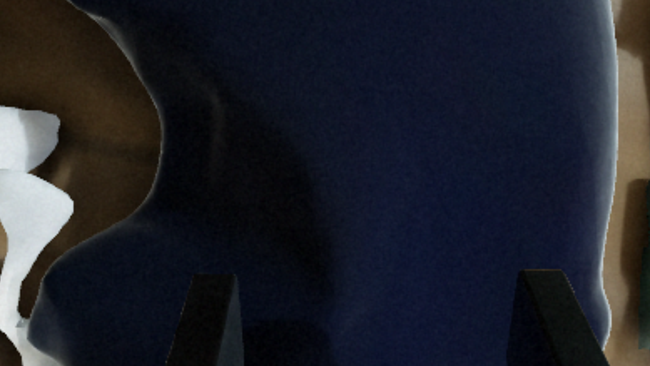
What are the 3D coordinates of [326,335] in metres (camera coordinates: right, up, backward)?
(0.000, -0.032, -0.141)

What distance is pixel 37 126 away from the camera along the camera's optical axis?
0.625 ft

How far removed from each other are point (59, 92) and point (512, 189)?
0.135 m

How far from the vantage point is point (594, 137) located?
18.0cm

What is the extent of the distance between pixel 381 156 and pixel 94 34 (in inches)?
4.24

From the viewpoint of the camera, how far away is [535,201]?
0.562 ft

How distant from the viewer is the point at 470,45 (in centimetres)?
16.5

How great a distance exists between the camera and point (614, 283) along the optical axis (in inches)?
10.53

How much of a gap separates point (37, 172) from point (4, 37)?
0.136ft

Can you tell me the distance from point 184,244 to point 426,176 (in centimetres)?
5.9

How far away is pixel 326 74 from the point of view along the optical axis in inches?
5.97

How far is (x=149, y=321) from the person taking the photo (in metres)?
0.142

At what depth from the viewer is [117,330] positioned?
0.467 feet

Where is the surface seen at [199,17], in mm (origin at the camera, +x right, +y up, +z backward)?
(-29, 38, -155)

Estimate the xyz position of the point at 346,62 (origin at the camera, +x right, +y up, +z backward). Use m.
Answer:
(0.005, 0.028, -0.153)

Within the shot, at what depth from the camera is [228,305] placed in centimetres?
10.5
